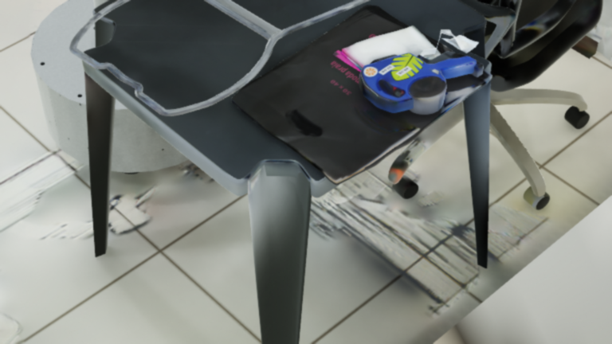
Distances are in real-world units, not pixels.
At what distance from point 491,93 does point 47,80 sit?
1132 millimetres

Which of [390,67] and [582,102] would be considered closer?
[390,67]

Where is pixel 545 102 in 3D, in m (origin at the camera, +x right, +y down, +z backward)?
(0.629, -0.183, -3.049)

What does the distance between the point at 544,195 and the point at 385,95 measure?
91.0cm

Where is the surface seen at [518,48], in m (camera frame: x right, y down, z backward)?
(0.477, -0.276, -2.608)

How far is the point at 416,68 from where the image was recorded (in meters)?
2.202

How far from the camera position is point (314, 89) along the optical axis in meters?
2.223

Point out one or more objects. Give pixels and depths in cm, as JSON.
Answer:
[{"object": "clear plastic hanger", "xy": [274, 37], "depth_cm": 233.4}, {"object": "white label strip", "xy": [460, 41], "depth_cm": 225.5}, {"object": "blue price label gun", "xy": [379, 78], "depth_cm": 218.5}]

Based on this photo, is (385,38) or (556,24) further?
(556,24)

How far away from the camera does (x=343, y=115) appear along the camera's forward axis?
2173 millimetres

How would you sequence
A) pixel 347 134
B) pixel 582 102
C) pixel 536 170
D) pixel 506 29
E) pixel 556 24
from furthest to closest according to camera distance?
pixel 582 102
pixel 536 170
pixel 556 24
pixel 506 29
pixel 347 134

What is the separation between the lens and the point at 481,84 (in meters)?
2.235

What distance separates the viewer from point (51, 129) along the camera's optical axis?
2.999 meters

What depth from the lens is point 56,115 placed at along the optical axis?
2.907m

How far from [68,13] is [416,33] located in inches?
43.84

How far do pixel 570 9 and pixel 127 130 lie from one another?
110.8cm

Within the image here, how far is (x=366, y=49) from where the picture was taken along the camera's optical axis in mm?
2294

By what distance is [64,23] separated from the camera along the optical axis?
9.890 feet
